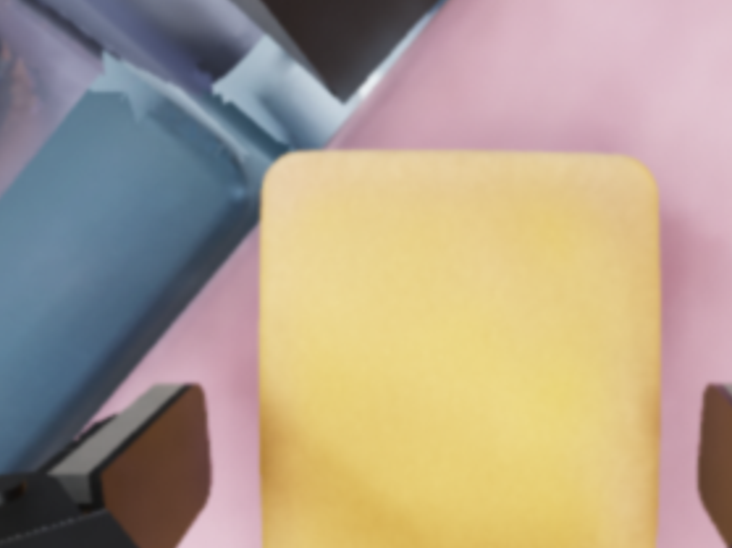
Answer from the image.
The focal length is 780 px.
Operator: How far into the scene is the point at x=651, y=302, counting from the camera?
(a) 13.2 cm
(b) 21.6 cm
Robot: (a) 13.2 cm
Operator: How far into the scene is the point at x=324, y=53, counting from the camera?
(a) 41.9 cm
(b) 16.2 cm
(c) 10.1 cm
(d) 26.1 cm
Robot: (a) 41.9 cm
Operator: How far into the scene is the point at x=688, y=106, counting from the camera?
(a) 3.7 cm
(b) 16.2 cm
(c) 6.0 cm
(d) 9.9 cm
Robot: (b) 16.2 cm
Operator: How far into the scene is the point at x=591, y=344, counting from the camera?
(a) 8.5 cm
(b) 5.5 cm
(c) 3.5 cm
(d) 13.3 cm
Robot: (d) 13.3 cm
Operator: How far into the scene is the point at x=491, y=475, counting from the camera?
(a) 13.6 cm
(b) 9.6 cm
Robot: (a) 13.6 cm
